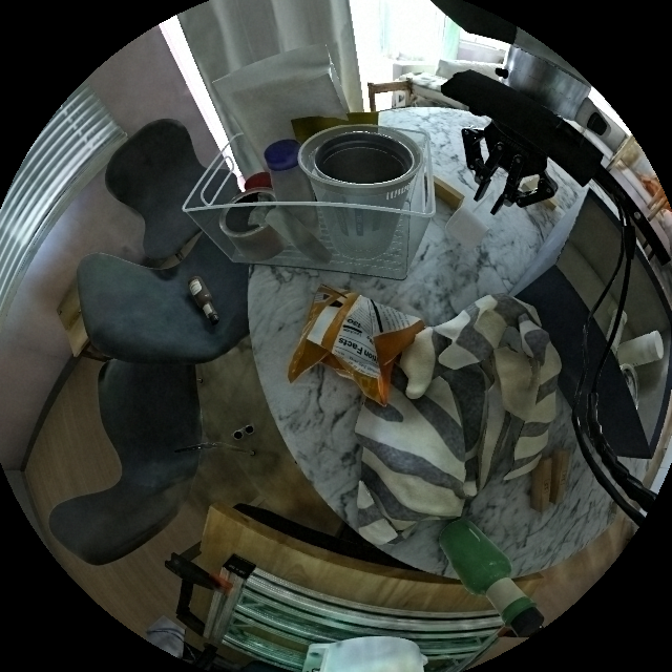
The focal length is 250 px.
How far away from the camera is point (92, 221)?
0.716m

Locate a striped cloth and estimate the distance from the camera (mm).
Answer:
(420,439), 209 mm

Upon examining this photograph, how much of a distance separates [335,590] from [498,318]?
15.96 inches

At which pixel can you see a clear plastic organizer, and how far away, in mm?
(378,245), 230 mm

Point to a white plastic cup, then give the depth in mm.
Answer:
(469, 232), 266 mm

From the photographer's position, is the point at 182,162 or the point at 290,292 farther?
the point at 182,162

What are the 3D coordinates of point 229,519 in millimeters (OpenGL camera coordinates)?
(-149, -256, -257)

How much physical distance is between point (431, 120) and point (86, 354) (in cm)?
187.4

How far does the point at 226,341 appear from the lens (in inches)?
23.30

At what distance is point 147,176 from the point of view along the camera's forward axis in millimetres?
709

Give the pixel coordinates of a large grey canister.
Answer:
(391,194)

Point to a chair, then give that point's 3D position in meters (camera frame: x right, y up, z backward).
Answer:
(135, 396), at (-0.635, -0.192, -0.588)

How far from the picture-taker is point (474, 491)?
179 millimetres

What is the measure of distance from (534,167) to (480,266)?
0.158 meters

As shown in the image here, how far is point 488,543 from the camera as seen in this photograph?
5.72 inches

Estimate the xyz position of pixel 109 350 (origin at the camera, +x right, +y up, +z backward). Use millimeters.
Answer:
(-376, -24, -289)

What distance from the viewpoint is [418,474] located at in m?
0.190

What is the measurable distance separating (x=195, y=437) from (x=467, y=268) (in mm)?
699

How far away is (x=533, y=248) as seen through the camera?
29.2 centimetres

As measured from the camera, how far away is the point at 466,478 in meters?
0.189

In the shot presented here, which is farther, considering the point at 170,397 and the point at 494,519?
the point at 170,397

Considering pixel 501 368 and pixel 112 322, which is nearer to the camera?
pixel 501 368
